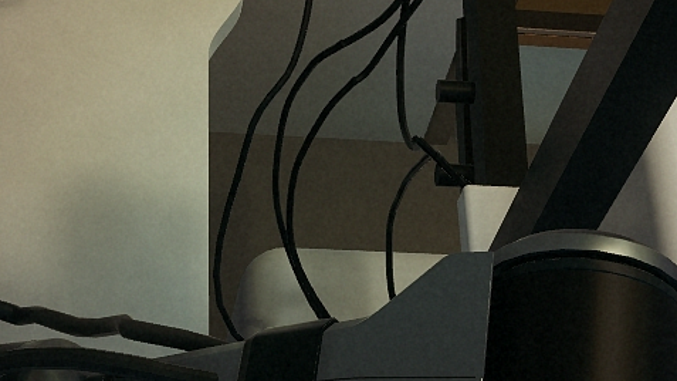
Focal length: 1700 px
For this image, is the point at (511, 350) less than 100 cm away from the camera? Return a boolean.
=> true
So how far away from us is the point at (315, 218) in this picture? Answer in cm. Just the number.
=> 190.4
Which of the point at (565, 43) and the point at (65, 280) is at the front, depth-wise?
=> point at (65, 280)
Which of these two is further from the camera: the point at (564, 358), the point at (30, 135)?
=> point at (30, 135)
